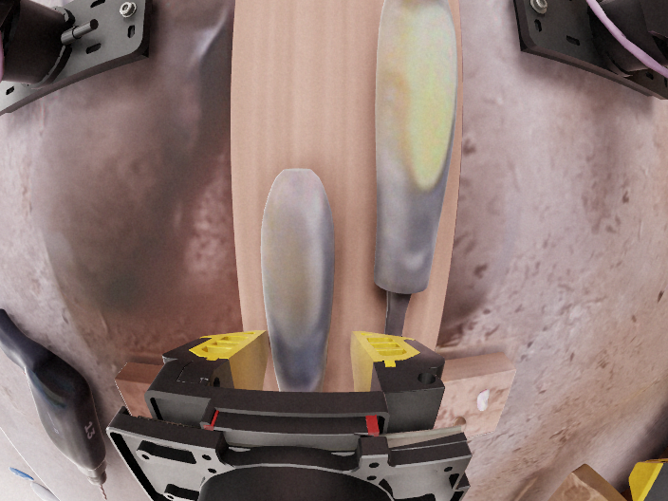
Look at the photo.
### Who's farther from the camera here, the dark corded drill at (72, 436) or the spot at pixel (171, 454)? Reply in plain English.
The farther one is the dark corded drill at (72, 436).

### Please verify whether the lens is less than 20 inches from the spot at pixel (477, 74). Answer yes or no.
Yes

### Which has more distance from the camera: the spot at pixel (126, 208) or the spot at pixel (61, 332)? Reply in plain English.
The more distant is the spot at pixel (61, 332).

